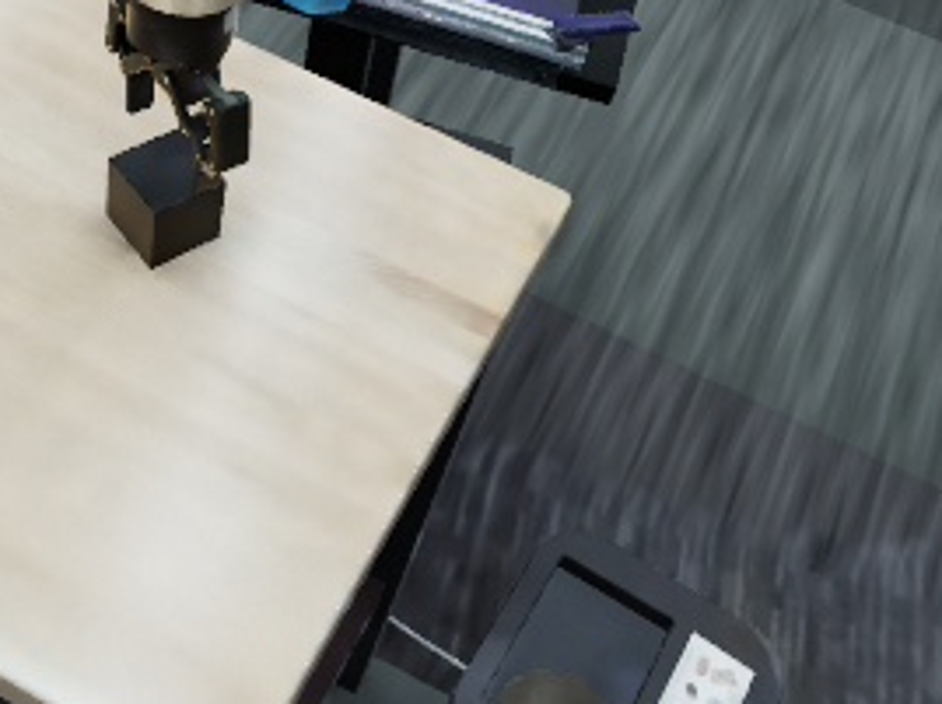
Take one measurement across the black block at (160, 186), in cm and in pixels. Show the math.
Actual span ≈ 9.2 cm
Edges: (139, 144), (192, 249)
Span in pixels = √((192 - 139)² + (249 - 144)²) = 118 px
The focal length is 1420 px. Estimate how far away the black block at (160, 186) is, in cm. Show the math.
Depth = focal length · actual span / span in pixels = 1420 · 9.2 / 118 = 110.7 cm
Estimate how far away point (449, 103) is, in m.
2.703
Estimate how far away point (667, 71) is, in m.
2.839
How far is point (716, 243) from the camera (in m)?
2.568
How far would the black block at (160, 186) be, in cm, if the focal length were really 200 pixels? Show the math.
Depth = focal length · actual span / span in pixels = 200 · 9.2 / 118 = 15.6 cm
